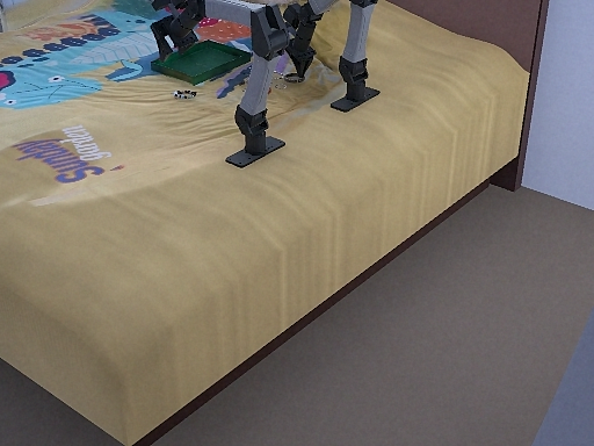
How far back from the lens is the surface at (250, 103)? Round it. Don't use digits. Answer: Two hundred fifty-five centimetres.
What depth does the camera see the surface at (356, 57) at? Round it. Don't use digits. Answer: Two hundred eighty-nine centimetres.
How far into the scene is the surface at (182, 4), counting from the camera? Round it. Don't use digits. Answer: Two hundred fifty-seven centimetres.
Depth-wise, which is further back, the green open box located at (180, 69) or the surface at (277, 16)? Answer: The green open box located at (180, 69).
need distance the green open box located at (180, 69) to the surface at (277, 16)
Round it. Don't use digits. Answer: Eighty-eight centimetres.
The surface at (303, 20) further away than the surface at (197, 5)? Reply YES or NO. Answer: YES.
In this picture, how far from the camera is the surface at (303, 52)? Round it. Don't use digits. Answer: Three hundred seven centimetres.
